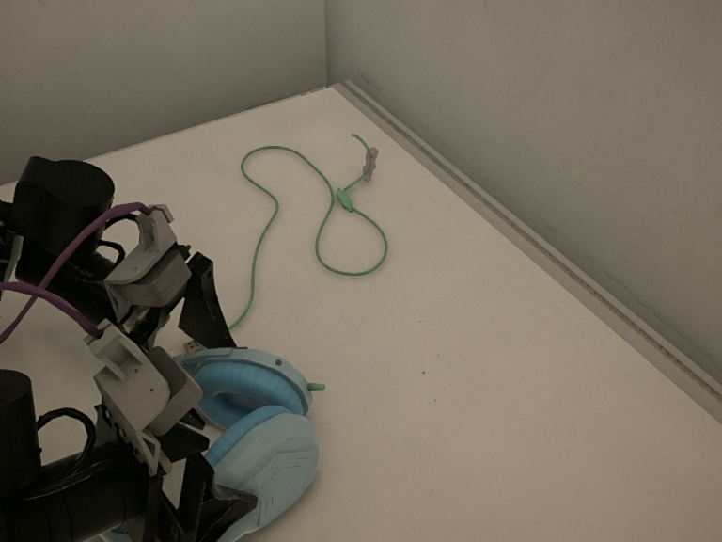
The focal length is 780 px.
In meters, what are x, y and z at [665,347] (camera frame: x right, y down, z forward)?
(0.324, 0.082, 0.829)

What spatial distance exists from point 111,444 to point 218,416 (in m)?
0.186

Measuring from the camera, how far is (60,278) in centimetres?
65.8

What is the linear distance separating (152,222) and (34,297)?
0.103m

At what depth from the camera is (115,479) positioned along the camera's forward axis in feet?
1.696

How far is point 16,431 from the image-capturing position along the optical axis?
1.494 feet

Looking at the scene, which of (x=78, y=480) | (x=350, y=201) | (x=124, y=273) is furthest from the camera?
(x=350, y=201)

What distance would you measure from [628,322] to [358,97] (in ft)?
1.882

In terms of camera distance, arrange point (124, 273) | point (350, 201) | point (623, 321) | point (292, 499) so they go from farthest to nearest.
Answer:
1. point (350, 201)
2. point (623, 321)
3. point (292, 499)
4. point (124, 273)

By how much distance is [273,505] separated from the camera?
63.4 centimetres

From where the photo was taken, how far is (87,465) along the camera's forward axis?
0.516m

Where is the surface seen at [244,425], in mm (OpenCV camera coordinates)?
(-93, 124, 627)

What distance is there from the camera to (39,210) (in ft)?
2.045

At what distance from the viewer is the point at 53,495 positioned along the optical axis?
49.2 centimetres

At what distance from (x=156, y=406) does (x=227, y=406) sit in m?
0.248

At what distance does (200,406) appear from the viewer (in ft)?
2.346

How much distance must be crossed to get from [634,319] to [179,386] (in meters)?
0.557

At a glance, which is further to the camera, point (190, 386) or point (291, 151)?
point (291, 151)

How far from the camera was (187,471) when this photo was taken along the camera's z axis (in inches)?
20.34

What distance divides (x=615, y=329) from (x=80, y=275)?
55.1 cm

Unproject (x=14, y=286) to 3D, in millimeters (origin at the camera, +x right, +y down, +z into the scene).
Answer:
(-215, 10, 484)

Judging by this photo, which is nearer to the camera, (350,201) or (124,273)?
(124,273)
